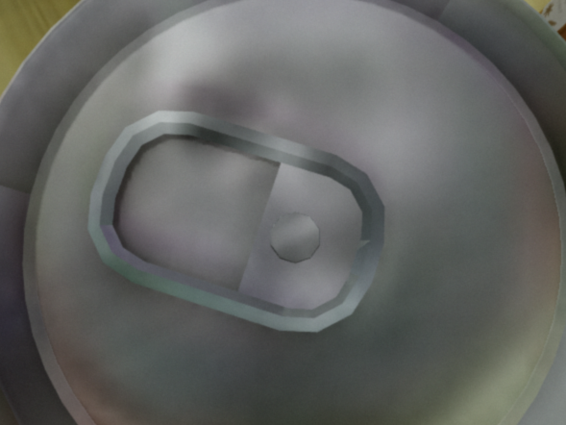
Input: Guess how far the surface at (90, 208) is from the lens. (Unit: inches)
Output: 1.5 in
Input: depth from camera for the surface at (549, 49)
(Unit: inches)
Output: 1.4 in
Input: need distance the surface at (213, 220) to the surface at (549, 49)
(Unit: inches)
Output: 1.1 in
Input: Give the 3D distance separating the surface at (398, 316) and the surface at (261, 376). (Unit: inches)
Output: 0.5 in
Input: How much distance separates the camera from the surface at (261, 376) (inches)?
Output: 1.4 in
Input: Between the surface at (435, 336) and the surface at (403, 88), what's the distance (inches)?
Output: 0.8 in
